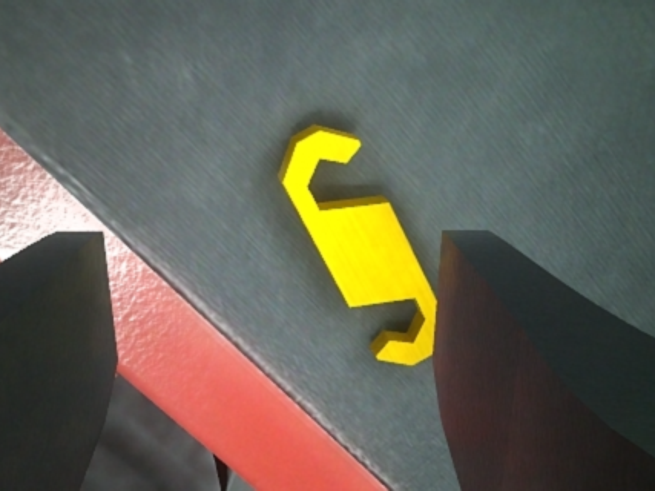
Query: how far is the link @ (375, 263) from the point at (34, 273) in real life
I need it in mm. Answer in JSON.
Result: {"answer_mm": 162}
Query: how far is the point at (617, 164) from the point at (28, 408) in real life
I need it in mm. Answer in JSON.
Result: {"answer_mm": 220}
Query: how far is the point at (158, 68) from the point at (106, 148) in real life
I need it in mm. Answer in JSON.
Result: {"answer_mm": 25}
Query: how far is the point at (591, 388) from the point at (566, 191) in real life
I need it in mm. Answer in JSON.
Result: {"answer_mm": 210}
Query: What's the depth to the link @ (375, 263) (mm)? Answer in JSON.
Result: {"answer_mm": 247}
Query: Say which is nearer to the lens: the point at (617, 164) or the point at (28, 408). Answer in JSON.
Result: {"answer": "point at (28, 408)"}
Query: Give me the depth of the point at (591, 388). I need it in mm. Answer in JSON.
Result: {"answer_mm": 65}
